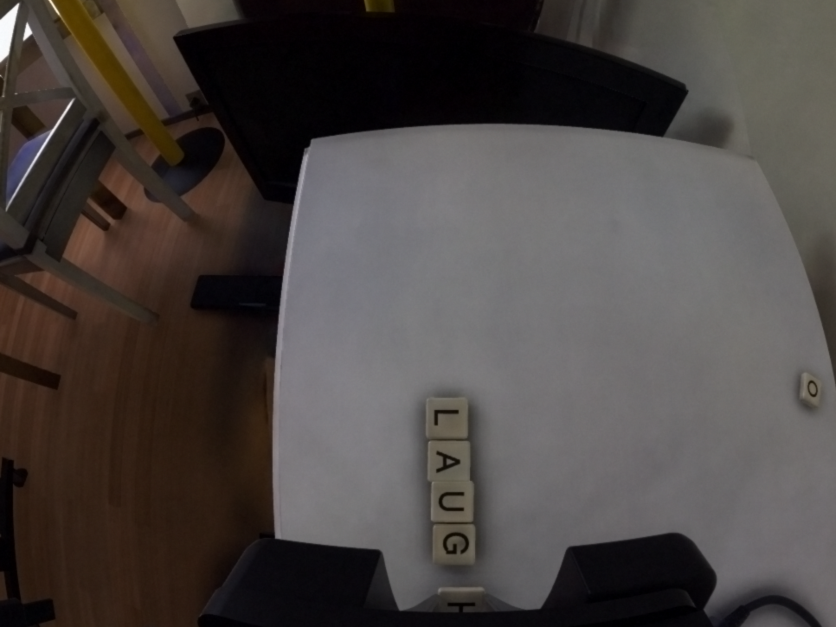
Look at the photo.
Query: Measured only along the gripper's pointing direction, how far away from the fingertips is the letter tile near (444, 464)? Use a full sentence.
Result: For the fingertips to be even with the letter tile near (444, 464), the arm must advance 1.8 inches.
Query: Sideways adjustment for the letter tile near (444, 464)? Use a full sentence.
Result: Measured sideways from the fingers, the position of the letter tile near (444, 464) is 0.3 inches left.
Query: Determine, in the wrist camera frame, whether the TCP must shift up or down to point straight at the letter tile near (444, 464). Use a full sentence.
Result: Judging by the wrist camera, the tool tip reaches alignment with the letter tile near (444, 464) by moving up.
